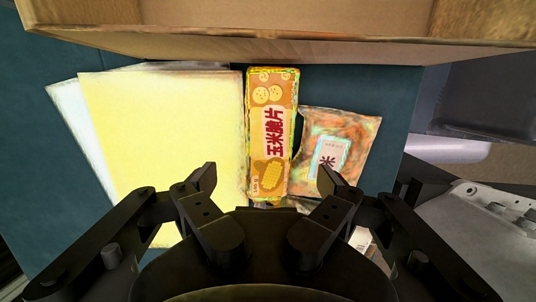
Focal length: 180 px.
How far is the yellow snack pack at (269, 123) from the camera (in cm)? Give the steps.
Physical size ≈ 17.0 cm
Edge pixels: (264, 202), (273, 66)
Apparent size = √((273 - 264)² + (202 - 66)²) = 136 px
Distance from the camera = focal length · physical size / apparent size = 180 · 17.0 / 136 = 22.5 cm
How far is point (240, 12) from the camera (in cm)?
20.7
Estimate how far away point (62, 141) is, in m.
0.27
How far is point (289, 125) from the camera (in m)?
0.21
